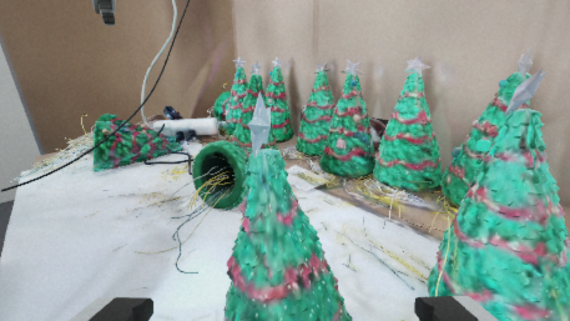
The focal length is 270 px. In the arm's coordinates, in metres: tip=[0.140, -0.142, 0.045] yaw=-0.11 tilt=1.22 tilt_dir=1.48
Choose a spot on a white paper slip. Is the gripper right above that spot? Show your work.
White paper slip: at (299, 182)
Going straight down, the gripper lands: below the image
Gap right in the image ≈ 0.013 m
Gap up in the image ≈ 0.355 m
Image right, in the arm's axes = (cos(yaw), sin(yaw)) = (cos(-0.11), sin(-0.11)) = (0.994, -0.110)
Image up, in the arm's axes = (-sin(yaw), cos(yaw)) = (0.110, 0.994)
Move = gap right × image right + gap up × image up = 0.013 × (0.994, -0.110) + 0.355 × (0.110, 0.994) = (0.052, 0.351) m
Target = tip + move = (0.140, -0.142) + (0.052, 0.351) = (0.192, 0.209) m
Distance to move = √(0.052² + 0.351²) = 0.355 m
Lined up (within 0.02 m)? 0.355 ≥ 0.02, so no
